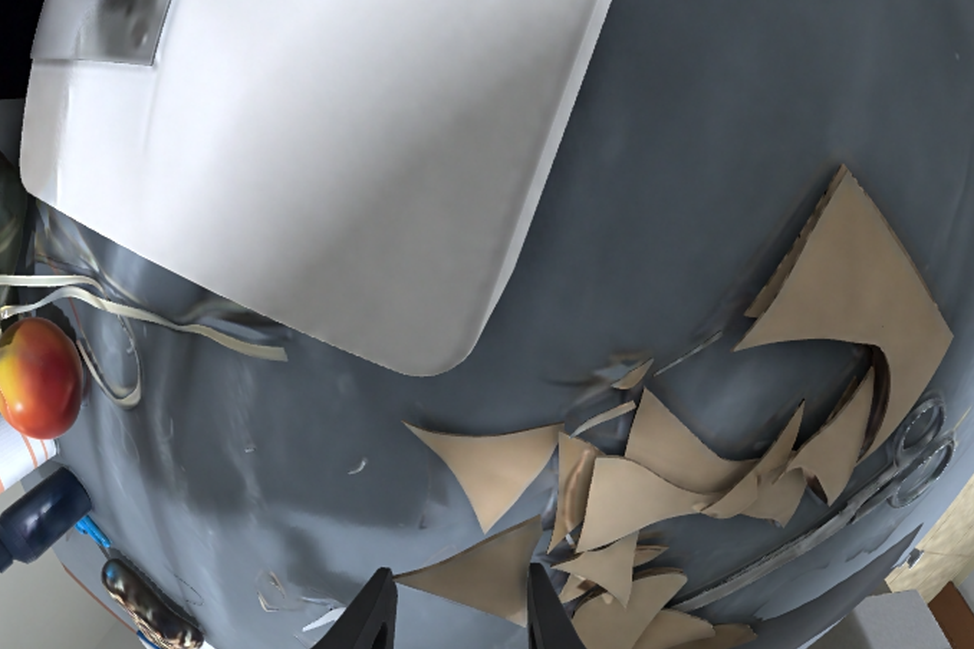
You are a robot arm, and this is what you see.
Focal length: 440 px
- how far is the metal scissors near [789, 549] away from the gripper tips
In centimeters, please.
- The metal scissors near [789, 549] are 16.5 cm away.
- Does the beige strip near [214, 335] lie left or right of the jaws?
- left
- What would it take, sideways and vertically, for the arm to point at the large offcut near [875, 289], in centimeters?
- Move the gripper 13.9 cm right and 7.1 cm up.
- Compute the up-down displacement of the beige strip near [214, 335] from the gripper's pointing axis in the gripper's frame. In centimeters, please.
- Shift 4.3 cm up to line up.
